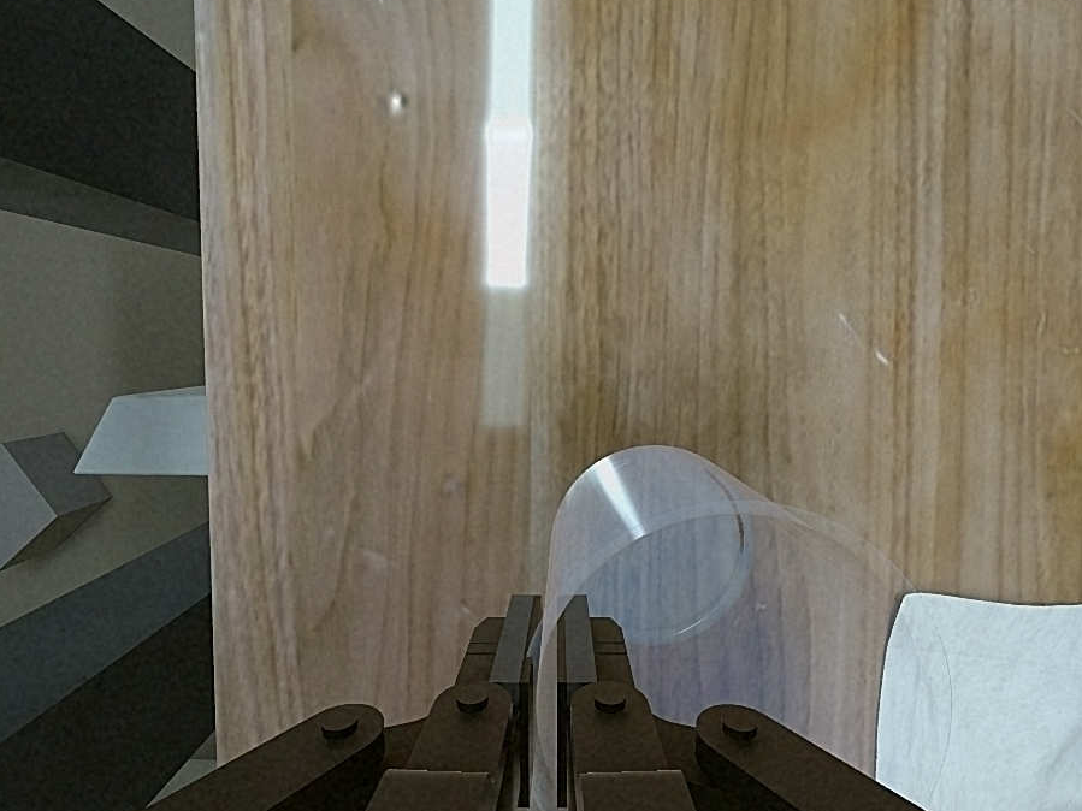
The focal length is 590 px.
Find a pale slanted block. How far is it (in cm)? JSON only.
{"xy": [157, 427], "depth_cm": 75.9}
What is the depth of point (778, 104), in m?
0.190
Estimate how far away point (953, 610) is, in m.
0.195
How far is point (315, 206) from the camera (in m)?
0.191
